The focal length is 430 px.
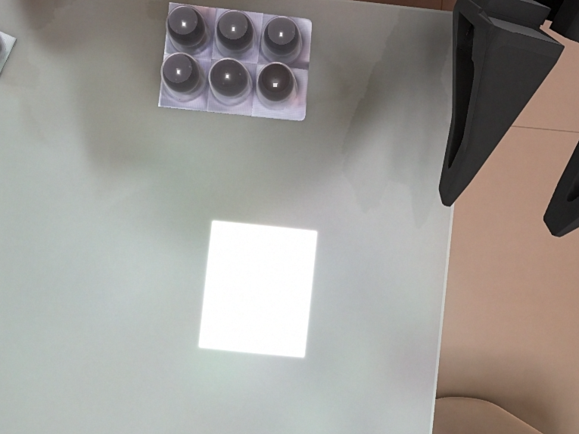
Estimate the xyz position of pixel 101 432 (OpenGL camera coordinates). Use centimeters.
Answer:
(-11.9, -13.6, -27.1)

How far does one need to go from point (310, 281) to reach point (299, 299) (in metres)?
0.013

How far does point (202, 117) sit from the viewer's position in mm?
274

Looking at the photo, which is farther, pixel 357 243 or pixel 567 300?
pixel 567 300

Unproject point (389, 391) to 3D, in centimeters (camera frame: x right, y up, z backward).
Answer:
(6.4, -11.2, -27.4)

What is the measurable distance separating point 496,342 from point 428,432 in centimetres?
49.5

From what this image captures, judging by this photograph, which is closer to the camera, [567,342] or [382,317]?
[382,317]

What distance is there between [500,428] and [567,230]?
507mm

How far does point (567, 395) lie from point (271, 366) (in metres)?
0.659

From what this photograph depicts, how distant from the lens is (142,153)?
0.273 meters

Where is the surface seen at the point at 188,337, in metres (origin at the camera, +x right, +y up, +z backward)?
(-0.064, -0.077, -0.272)

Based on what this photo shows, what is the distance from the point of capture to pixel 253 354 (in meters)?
0.273

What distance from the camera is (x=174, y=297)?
10.73 inches

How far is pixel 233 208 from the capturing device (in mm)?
274

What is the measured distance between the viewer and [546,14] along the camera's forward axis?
0.438 ft

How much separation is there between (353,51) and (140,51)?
137mm

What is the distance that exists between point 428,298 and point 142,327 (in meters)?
0.184

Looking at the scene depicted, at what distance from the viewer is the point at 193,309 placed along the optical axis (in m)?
0.273

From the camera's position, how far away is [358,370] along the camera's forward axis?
27.4 centimetres

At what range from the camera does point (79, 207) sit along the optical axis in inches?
10.71
